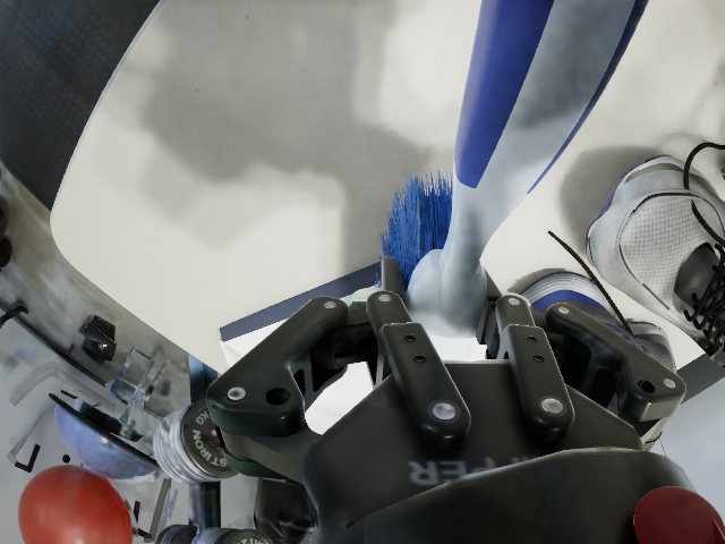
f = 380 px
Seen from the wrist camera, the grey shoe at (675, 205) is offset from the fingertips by 0.15 m right.
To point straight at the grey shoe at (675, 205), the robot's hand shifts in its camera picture up.
